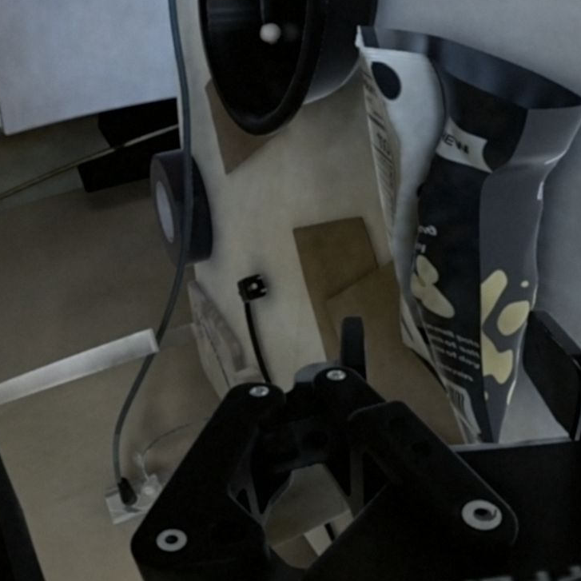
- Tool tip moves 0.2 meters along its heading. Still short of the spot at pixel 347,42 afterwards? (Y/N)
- N.
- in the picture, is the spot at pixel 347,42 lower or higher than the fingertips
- Higher.
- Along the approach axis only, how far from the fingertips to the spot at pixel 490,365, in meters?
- 0.017 meters.
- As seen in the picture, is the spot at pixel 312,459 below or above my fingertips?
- Below.
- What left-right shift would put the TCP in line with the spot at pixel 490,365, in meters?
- Right: 0.025 meters.
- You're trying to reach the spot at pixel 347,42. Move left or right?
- Left.
